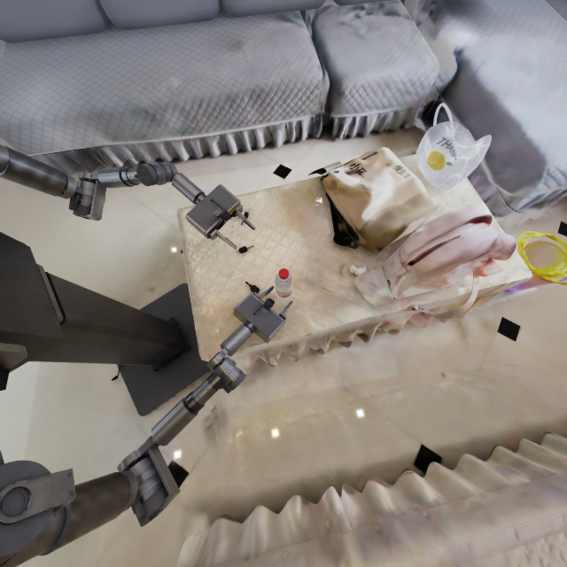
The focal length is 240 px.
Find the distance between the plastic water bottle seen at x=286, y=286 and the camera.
74.9 cm

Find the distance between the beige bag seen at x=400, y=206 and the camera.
87.0 cm

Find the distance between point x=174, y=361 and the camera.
119.0 cm

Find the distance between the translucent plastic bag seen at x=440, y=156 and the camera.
97.6 cm

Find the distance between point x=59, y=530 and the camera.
39.3 cm

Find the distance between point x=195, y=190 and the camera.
72.9 cm

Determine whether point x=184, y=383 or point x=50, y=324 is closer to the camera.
point x=50, y=324

